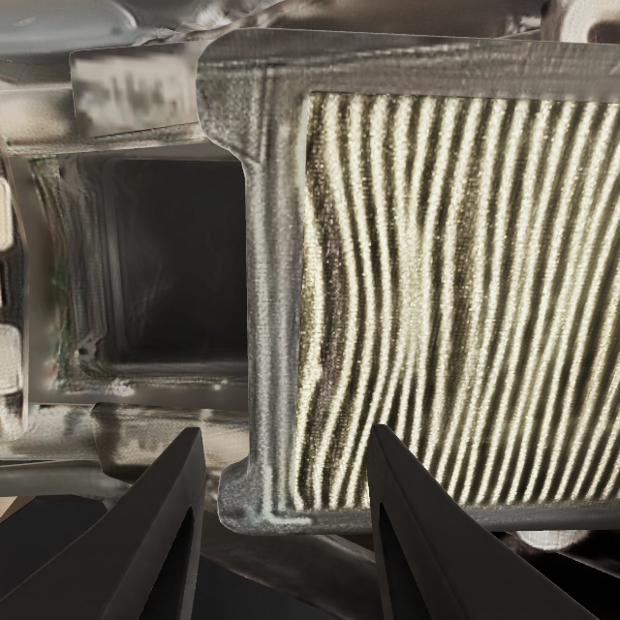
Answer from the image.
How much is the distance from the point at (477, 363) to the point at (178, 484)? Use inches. 3.0 in or so.
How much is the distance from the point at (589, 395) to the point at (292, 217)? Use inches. 3.5 in or so.
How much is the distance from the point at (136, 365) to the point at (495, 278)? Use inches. 9.6 in or so.
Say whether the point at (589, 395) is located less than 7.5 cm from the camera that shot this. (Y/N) N.
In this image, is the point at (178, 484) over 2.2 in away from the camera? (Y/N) Y.
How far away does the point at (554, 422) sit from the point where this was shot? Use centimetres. It's about 13.9 cm away.
